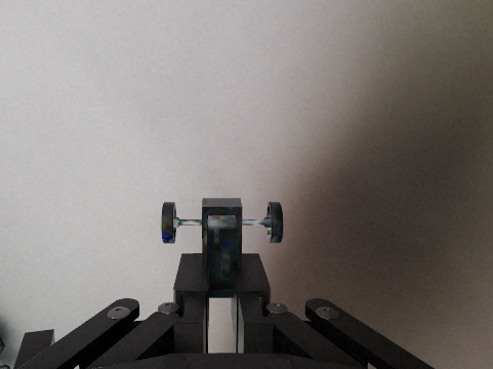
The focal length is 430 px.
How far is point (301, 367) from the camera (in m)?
0.065
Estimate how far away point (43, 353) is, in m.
0.076
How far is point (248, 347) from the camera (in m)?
0.084
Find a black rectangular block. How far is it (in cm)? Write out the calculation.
Position in the image: (223, 245)
Opposite edges: (221, 197), (221, 298)
Size in pixels = 298 − 197 = 101 px
Real size ≈ 2.5 cm
Depth = focal length × real size ÷ size in pixels = 430 × 2.5 ÷ 101 = 10.6 cm
